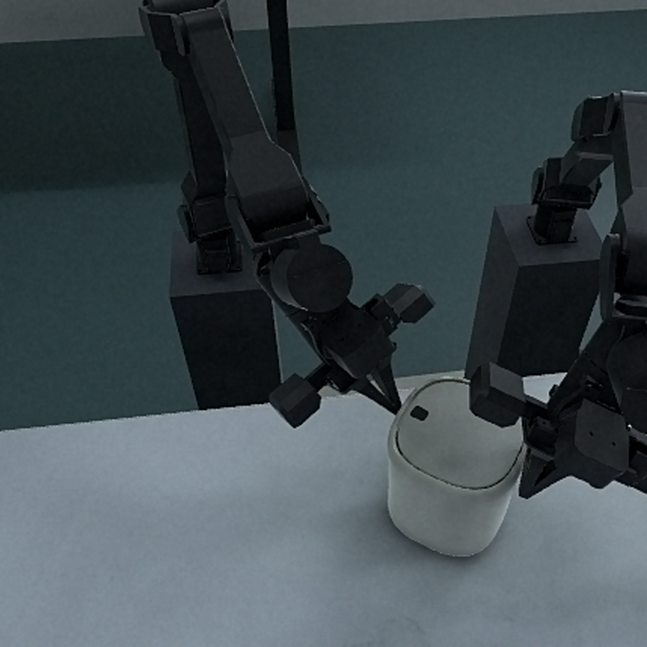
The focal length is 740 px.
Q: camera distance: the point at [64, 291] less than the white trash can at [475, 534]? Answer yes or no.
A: no
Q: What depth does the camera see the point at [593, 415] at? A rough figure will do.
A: 0.6 metres
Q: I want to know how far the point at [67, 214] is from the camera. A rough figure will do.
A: 2.4 metres
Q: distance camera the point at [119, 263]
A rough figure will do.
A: 2.2 metres
